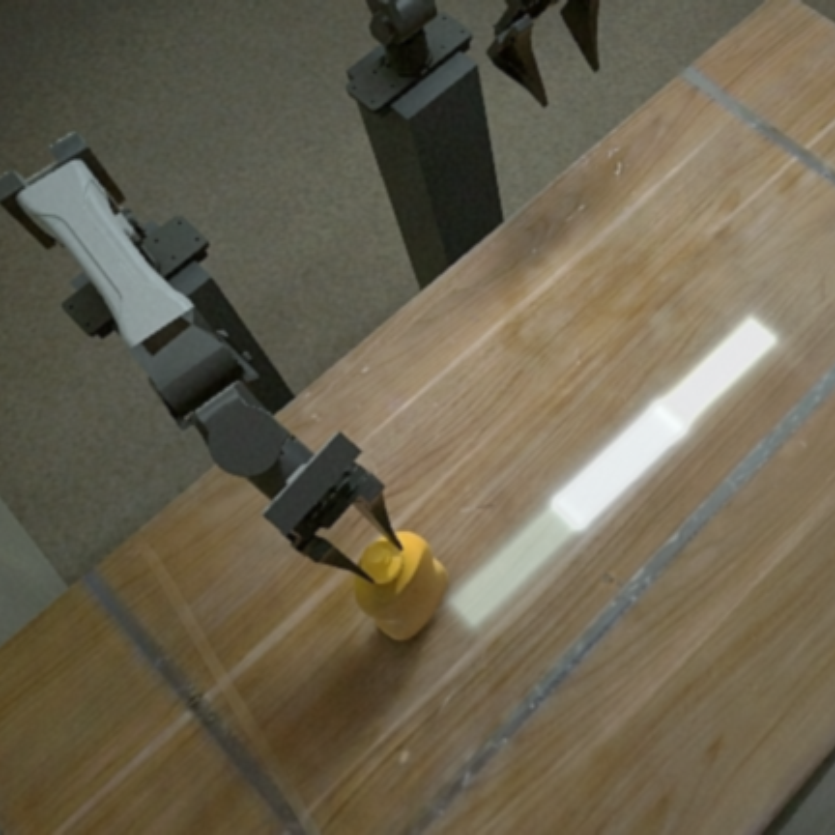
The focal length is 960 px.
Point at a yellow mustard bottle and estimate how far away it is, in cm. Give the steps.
Pixel: (406, 598)
Opposite edges: (372, 618), (432, 555)
Size in pixels = sqrt((432 - 372)^2 + (618 - 555)^2) = 87 px
Real size: about 8.9 cm
Distance = focal length * real size / size in pixels = 960 * 8.9 / 87 = 98.2 cm
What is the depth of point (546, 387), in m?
1.19
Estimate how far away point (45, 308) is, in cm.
233.4
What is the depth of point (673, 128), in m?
1.35
